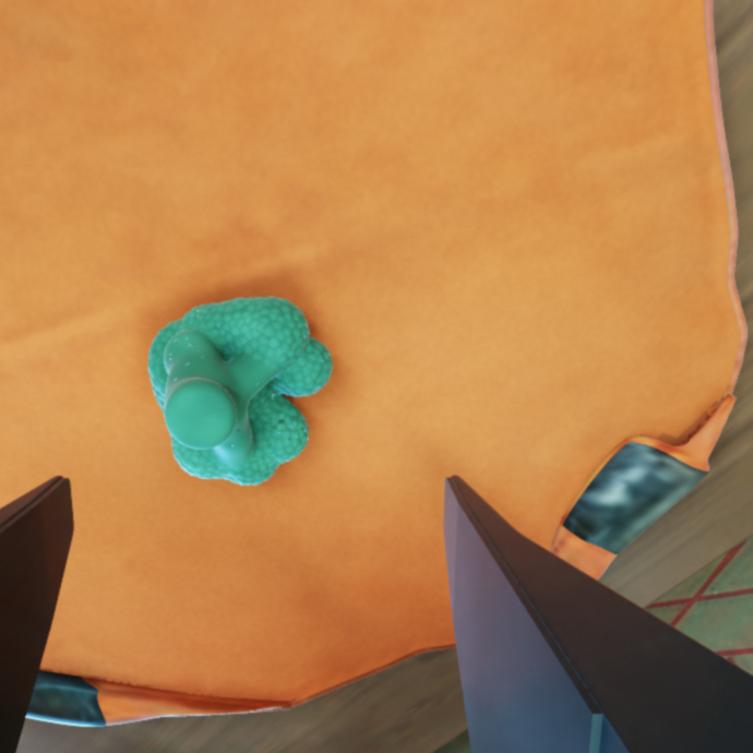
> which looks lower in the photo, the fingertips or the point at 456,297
the fingertips
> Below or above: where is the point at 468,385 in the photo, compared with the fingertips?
above
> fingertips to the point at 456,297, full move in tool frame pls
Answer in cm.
5.1 cm to the right / 3.5 cm up / 7.4 cm forward
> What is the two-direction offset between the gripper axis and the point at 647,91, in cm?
9.7 cm to the right / 9.0 cm up
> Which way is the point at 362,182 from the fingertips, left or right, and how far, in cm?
2.3 cm to the right
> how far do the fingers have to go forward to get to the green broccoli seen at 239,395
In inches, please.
~1.4 in
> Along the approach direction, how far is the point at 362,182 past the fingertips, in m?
~0.064 m
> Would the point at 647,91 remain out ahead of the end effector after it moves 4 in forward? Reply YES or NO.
NO
